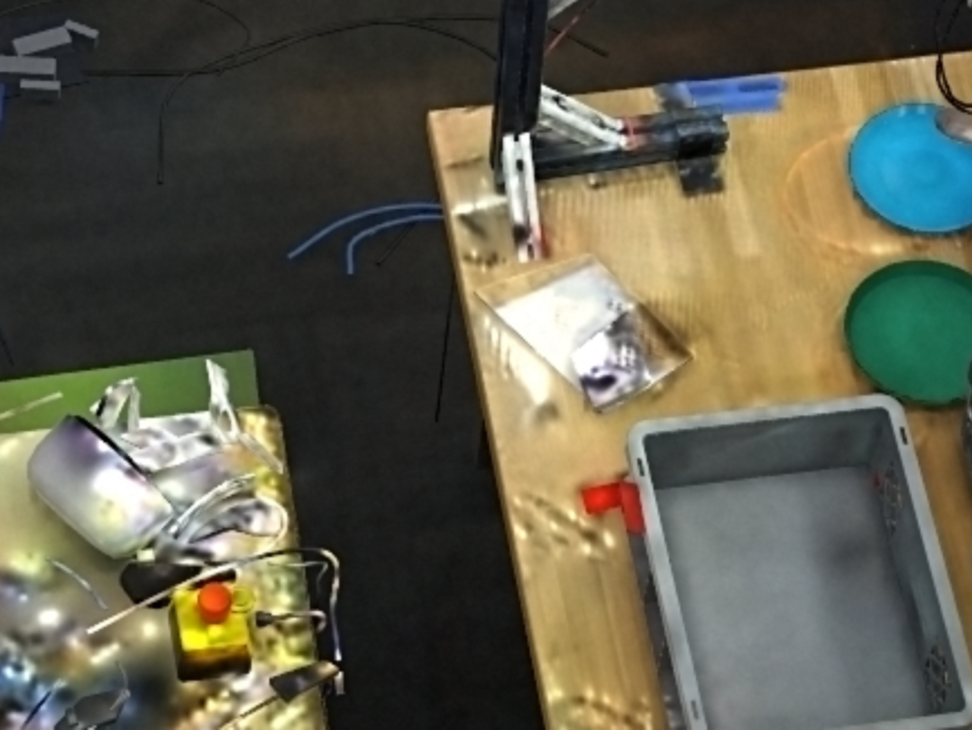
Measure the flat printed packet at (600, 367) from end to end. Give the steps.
Physical size ≈ 7.8 cm
Edges: (577, 378), (639, 349)
Size in pixels = sqrt((639 - 577)^2 + (378 - 349)^2) = 68 px
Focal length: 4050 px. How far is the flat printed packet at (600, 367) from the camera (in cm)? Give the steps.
Distance = focal length * physical size / size in pixels = 4050 * 7.8 / 68 = 464.6 cm
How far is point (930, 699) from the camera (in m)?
4.240
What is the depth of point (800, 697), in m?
4.243
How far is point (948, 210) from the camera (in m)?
4.571
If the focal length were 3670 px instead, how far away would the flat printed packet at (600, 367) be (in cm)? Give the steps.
Distance = focal length * physical size / size in pixels = 3670 * 7.8 / 68 = 421.0 cm
